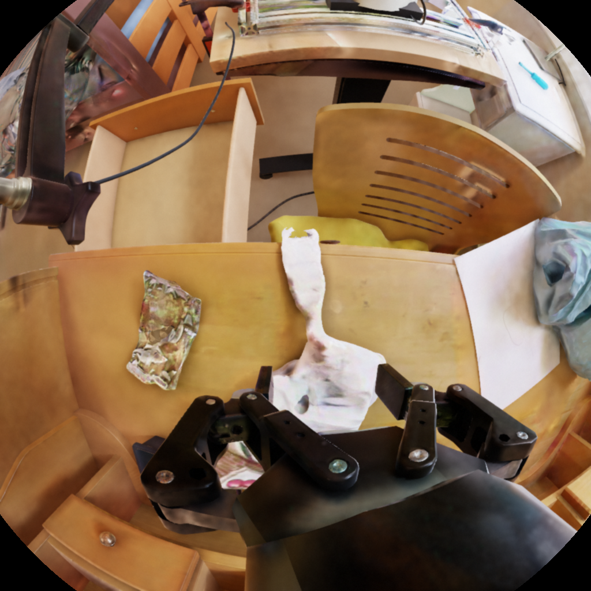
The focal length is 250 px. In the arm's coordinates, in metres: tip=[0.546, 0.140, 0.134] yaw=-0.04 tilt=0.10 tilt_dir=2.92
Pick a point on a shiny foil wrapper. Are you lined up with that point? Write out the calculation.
Shiny foil wrapper: pixel (178, 309)
Where the gripper would land: (318, 337)
Offset right in the image ~ -0.166 m
Offset up in the image ~ 0.021 m
Image right, in the arm's axes = (cos(yaw), sin(yaw)) = (cos(-0.04), sin(-0.04)) = (0.999, -0.040)
Image up, in the arm's axes = (-sin(yaw), cos(yaw)) = (0.040, 0.999)
Move = offset right * image right + offset up * image up = -0.166 * (0.999, -0.040) + 0.021 * (0.040, 0.999) = (-0.165, 0.028) m
New position = tip + move = (0.546, 0.140) + (-0.165, 0.028) = (0.381, 0.168) m
Length of the move = sqrt((-0.165)**2 + 0.028**2) = 0.167 m
Lined up (within 0.02 m)? 0.167 >= 0.02, so no
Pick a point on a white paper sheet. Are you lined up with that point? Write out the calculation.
White paper sheet: pixel (501, 290)
Where the gripper would land: (318, 337)
Offset right in the image ~ 0.267 m
Offset up in the image ~ 0.053 m
Image right, in the arm's axes = (cos(yaw), sin(yaw)) = (cos(-0.04), sin(-0.04)) = (0.999, -0.040)
Image up, in the arm's axes = (-sin(yaw), cos(yaw)) = (0.040, 0.999)
Move = offset right * image right + offset up * image up = 0.267 * (0.999, -0.040) + 0.053 * (0.040, 0.999) = (0.269, 0.042) m
New position = tip + move = (0.546, 0.140) + (0.269, 0.042) = (0.815, 0.182) m
Length of the move = sqrt(0.269**2 + 0.042**2) = 0.272 m
Lined up (within 0.02 m)? 0.272 >= 0.02, so no
